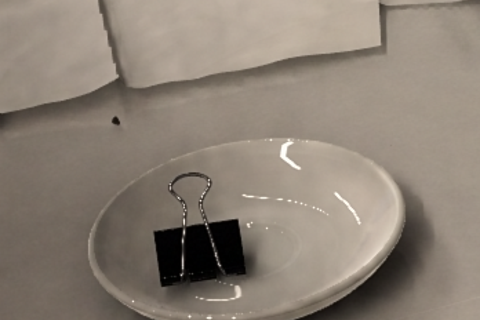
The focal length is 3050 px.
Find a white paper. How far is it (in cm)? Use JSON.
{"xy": [315, 0], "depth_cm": 133.6}
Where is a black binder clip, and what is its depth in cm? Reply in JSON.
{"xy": [182, 242], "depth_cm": 114.8}
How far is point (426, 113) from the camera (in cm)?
125.6
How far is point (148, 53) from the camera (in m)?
1.31
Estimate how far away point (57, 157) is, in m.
1.25
